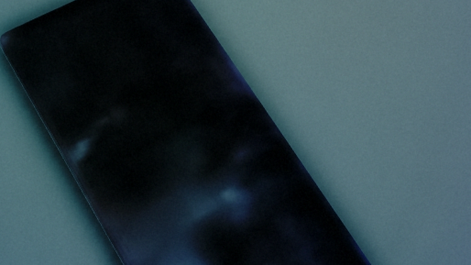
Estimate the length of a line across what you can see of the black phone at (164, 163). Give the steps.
Real size ≈ 7.6 cm
Opposite edges: (93, 212), (258, 99)
Size in the image = √((258 − 93)² + (212 − 99)²) = 200 px
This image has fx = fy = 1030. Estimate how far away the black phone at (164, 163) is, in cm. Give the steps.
Distance = focal length × real size ÷ size in the image = 1030 × 7.6 ÷ 200 = 39.1 cm
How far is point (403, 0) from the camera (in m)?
0.426
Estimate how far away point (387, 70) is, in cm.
41.0
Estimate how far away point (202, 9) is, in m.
0.423
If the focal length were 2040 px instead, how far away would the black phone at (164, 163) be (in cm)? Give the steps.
Distance = focal length × real size ÷ size in the image = 2040 × 7.6 ÷ 200 = 77.5 cm
